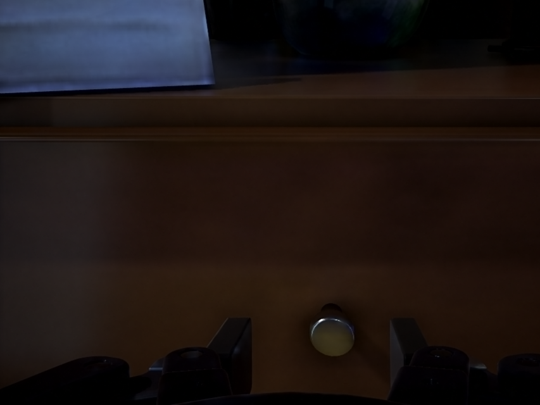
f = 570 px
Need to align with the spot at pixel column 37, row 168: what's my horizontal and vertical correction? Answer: 87mm left / 54mm up
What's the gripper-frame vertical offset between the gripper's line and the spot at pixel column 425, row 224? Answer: 36mm up
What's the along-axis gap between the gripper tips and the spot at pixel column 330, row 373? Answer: 27mm
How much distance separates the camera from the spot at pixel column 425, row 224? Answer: 179mm
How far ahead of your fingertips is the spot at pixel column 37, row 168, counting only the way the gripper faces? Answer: 8mm
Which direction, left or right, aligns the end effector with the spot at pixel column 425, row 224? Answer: right
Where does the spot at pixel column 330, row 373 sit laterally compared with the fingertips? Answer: 3mm right
